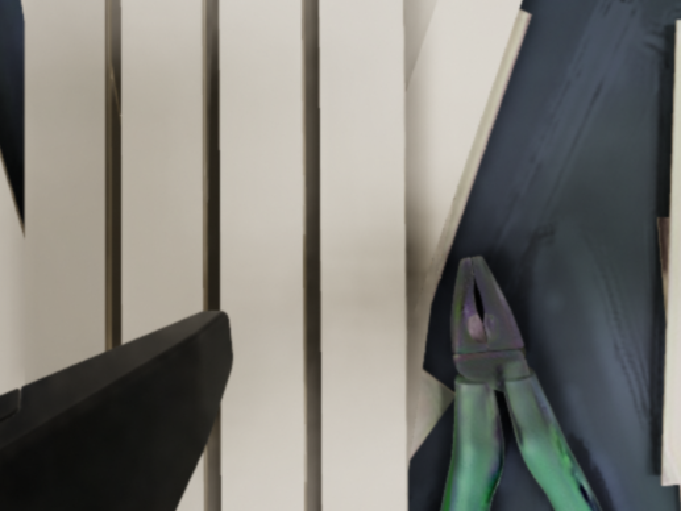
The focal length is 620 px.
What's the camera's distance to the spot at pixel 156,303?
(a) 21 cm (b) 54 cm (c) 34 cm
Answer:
a
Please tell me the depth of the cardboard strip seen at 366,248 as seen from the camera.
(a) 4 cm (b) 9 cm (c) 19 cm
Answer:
c
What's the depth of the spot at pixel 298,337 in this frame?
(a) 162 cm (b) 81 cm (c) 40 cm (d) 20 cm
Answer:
d
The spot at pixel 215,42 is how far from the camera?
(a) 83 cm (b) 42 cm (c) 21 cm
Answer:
c
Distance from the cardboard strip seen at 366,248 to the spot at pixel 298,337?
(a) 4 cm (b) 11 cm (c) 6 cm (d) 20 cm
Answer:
a
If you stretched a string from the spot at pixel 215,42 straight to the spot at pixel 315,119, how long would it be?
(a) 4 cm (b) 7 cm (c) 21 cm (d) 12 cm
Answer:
a
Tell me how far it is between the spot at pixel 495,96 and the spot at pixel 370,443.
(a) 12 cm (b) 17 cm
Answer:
a
